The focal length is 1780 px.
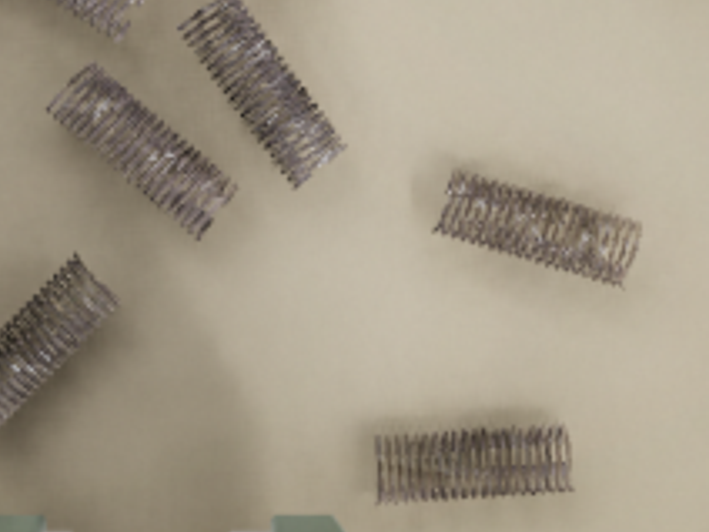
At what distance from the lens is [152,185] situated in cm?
13.7

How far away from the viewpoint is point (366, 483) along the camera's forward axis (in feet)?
0.472

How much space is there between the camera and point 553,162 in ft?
0.471

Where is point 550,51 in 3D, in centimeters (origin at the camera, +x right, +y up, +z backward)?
(1.6, 1.7, -14.3)

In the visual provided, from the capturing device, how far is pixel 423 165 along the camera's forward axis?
143mm

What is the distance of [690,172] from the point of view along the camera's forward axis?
5.69 inches

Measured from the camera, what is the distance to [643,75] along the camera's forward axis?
14.4 centimetres

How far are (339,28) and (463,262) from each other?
21 mm

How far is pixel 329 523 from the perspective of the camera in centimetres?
12.6

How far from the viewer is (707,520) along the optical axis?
5.75 inches

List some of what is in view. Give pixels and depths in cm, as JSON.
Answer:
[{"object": "dark spring", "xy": [520, 470], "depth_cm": 13.9}]

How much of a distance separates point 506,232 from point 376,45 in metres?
0.018

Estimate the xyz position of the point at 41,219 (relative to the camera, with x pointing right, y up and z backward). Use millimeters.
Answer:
(-25, 4, -141)
